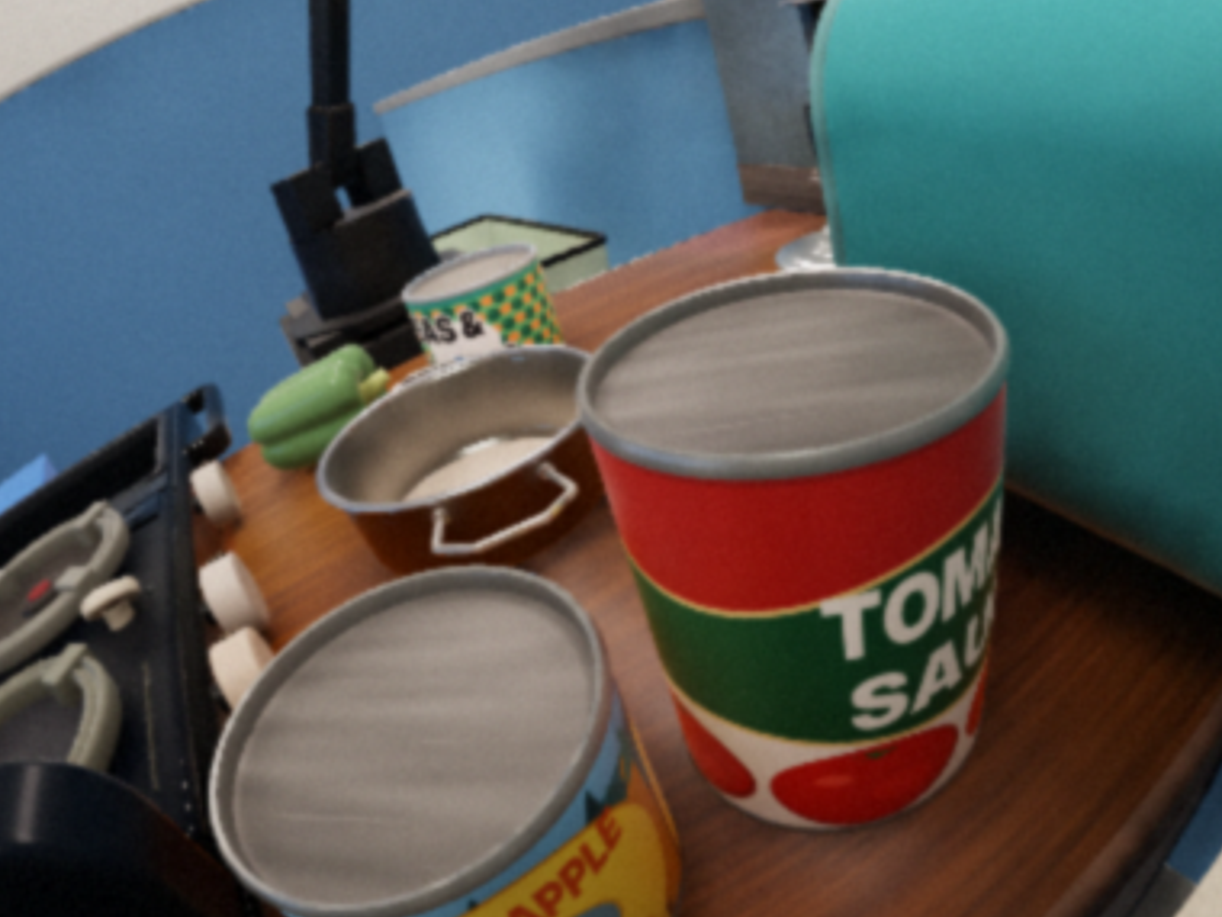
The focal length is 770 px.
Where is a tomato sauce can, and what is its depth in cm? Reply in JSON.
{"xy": [824, 641], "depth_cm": 10.2}
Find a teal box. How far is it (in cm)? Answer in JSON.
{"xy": [1049, 104], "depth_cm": 9.8}
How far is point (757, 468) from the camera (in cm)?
8.6
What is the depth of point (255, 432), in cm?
30.2
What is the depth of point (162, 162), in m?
1.354
